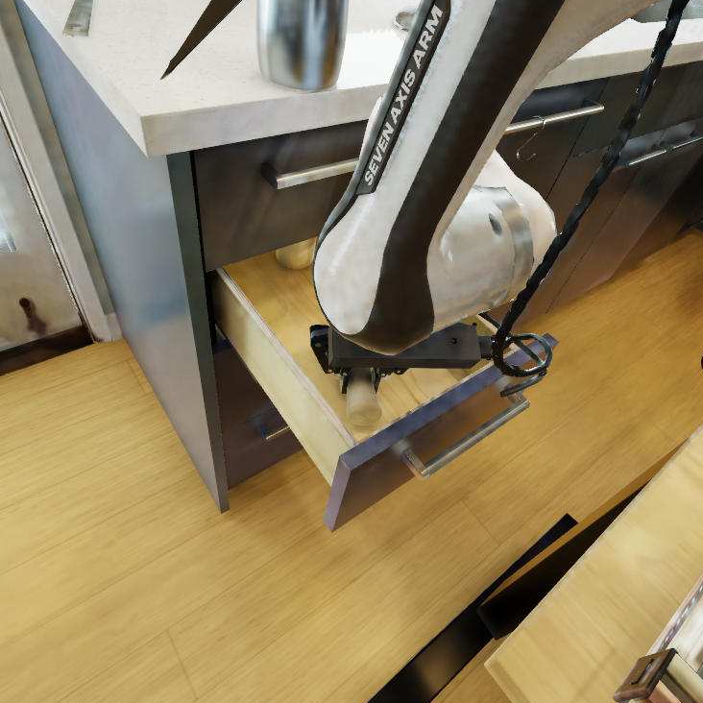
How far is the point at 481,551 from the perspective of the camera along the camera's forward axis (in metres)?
1.122

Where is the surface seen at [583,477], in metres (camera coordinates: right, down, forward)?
(0.635, 0.345, 1.294)

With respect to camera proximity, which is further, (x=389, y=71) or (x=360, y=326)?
(x=389, y=71)

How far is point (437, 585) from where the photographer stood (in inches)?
41.70

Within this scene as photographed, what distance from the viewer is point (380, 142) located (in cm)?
23.7

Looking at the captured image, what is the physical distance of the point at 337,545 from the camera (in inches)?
42.63

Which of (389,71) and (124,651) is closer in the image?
(389,71)

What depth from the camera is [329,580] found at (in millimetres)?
1032

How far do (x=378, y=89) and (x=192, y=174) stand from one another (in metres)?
0.216

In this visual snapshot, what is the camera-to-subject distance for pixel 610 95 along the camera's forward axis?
0.830 meters

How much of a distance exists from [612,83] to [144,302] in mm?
896

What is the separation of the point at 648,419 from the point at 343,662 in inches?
45.22

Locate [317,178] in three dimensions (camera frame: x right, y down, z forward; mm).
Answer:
(-37, -187, 507)

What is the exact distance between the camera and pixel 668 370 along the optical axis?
1.620m

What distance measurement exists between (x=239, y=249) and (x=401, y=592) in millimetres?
842

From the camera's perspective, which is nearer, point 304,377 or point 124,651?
point 304,377

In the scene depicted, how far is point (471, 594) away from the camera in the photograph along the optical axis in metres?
1.057

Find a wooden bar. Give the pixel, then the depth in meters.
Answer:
(369, 406), 0.547 meters

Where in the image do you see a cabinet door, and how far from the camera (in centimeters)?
(652,181), 128.4 centimeters
